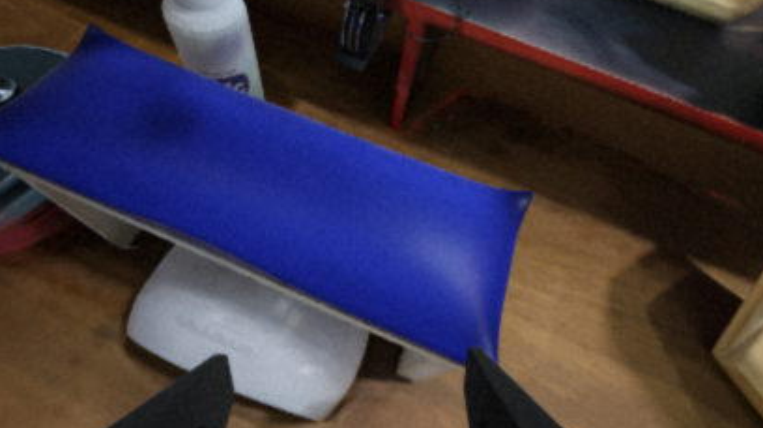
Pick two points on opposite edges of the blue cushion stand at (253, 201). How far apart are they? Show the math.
Physical size ≈ 29.4 cm
Edge pixels: (3, 106), (504, 297)
Size in pixels = √((504 − 3)² + (297 − 106)²) = 536 px
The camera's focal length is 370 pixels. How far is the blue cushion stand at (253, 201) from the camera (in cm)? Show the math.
Depth = focal length × physical size ÷ size in pixels = 370 × 29.4 ÷ 536 = 20.3 cm
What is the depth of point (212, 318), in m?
0.241
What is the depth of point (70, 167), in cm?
19.9
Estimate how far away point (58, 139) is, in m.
0.201
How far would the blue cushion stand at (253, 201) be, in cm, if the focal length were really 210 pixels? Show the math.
Depth = focal length × physical size ÷ size in pixels = 210 × 29.4 ÷ 536 = 11.5 cm
